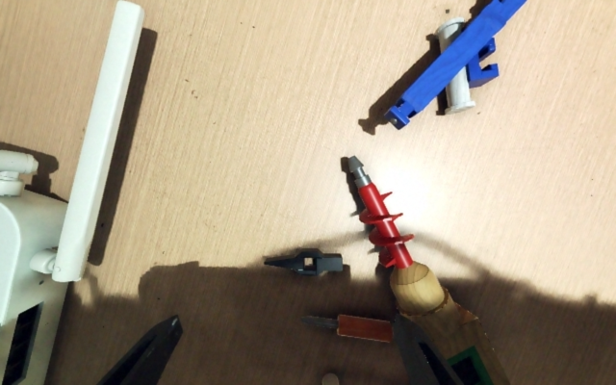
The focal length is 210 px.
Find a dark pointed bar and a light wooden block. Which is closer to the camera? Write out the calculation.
Dark pointed bar: pixel (322, 261), depth ≈ 13.6 cm
Light wooden block: pixel (458, 344), depth ≈ 11.2 cm
Compare the depths: 11.2 < 13.6
Closer: light wooden block
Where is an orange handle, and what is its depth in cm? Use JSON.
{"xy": [348, 322], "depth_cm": 13.6}
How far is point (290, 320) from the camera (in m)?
0.147
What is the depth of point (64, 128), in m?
0.148
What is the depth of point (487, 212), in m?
0.139
